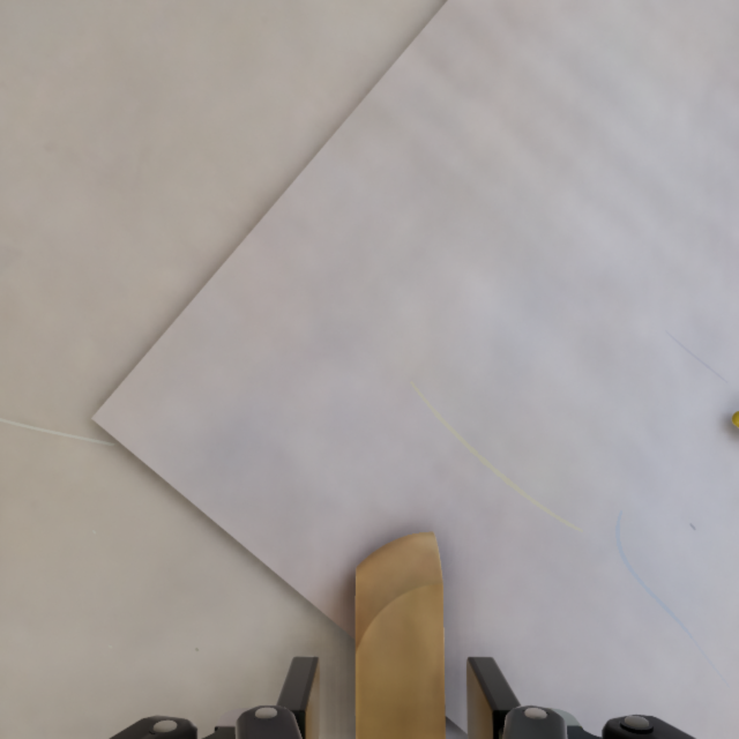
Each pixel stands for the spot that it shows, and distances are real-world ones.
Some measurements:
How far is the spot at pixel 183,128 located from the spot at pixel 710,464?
Approximately 19.3 cm.
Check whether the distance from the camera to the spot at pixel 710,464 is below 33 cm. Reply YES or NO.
YES
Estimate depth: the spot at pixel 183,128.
It's about 21.2 cm away.
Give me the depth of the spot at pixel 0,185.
Around 21.0 cm.
